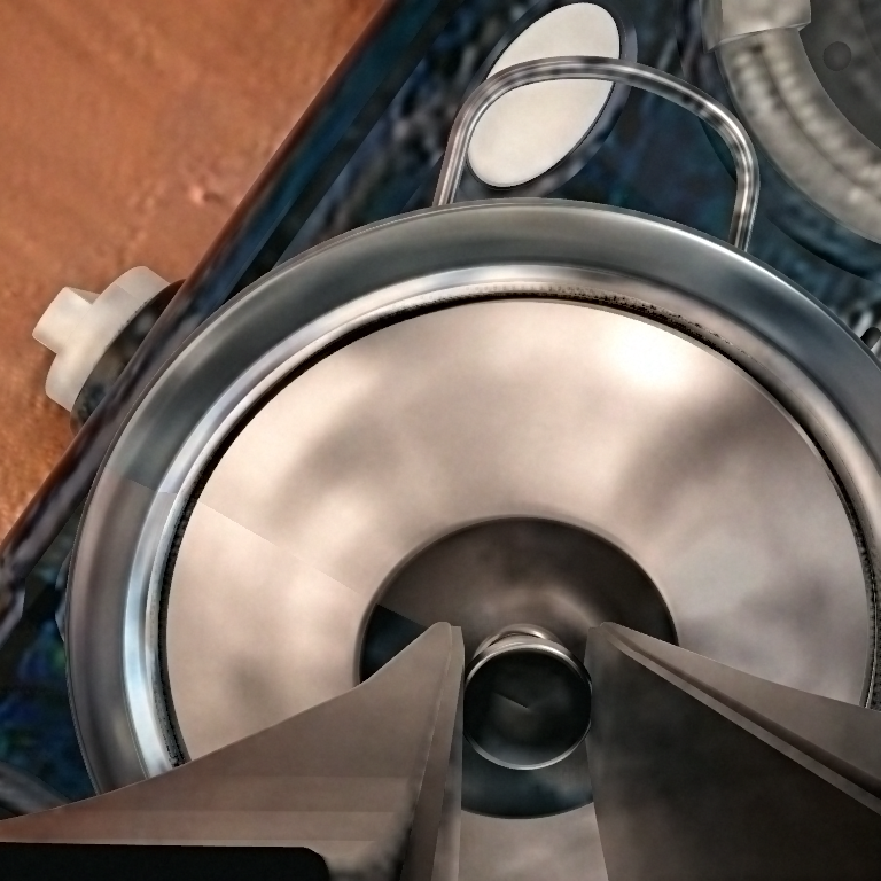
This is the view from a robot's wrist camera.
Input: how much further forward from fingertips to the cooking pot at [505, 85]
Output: 4.2 cm.
